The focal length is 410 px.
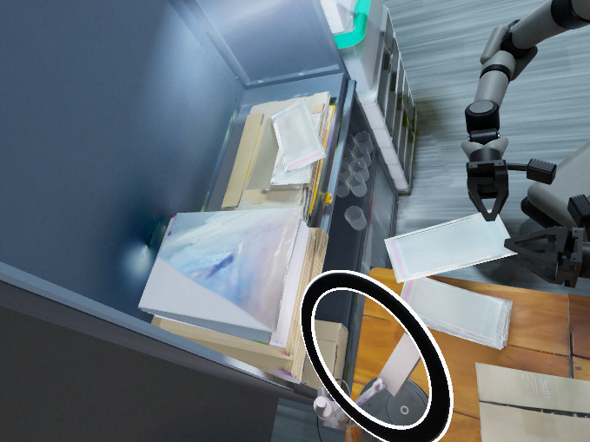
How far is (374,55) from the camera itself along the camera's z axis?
1.24 metres

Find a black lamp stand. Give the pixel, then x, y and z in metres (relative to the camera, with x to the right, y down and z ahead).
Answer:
(392, 417), at (0.201, 0.410, 0.928)

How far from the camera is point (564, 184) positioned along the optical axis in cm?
126.7

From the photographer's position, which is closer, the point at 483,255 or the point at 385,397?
the point at 483,255

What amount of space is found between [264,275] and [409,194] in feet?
3.62

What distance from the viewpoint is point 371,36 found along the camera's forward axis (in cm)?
119.0

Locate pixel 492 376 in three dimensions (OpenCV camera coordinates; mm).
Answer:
(373, 293, 850)

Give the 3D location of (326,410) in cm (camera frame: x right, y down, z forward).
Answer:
(4.6, 29.0, 66.8)

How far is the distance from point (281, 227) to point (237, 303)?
0.15 meters

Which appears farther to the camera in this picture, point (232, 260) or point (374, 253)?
point (374, 253)

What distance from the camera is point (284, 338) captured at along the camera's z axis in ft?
2.32

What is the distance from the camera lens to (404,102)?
1.59 meters

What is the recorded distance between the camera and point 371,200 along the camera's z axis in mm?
1303

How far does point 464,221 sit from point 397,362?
0.29m

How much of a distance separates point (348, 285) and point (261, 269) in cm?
19.6

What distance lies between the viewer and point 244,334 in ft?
2.24

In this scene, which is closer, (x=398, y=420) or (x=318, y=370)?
(x=318, y=370)

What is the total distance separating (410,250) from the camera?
2.659ft

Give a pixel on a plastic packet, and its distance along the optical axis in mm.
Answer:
(447, 310), 954 mm
